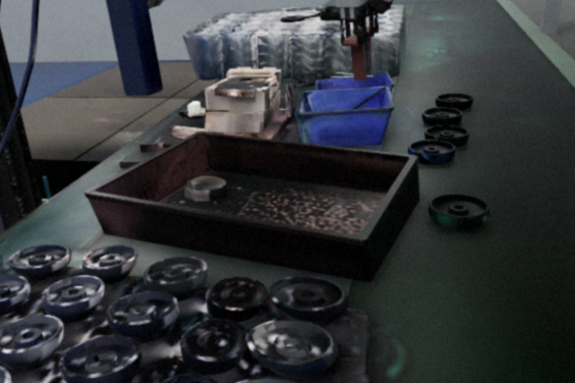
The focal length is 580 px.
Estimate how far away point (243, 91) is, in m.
0.831
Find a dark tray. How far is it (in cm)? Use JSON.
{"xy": [337, 170], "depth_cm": 73.5}
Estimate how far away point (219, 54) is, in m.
1.377
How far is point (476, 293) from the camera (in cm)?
51.8
